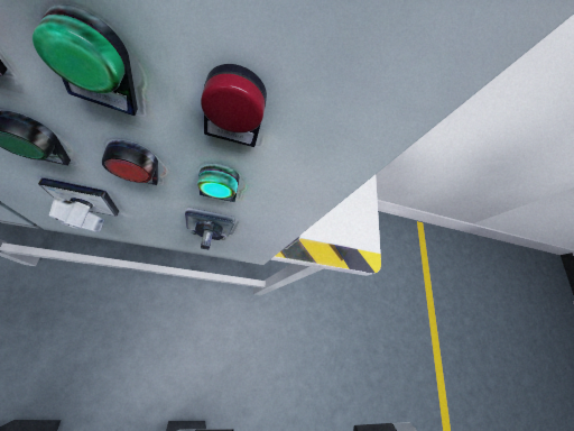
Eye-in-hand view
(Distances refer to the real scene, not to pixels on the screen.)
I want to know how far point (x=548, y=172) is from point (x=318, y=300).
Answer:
approx. 1.27 metres
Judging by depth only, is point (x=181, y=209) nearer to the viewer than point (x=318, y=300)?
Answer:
yes
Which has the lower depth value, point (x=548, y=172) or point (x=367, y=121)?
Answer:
point (x=367, y=121)
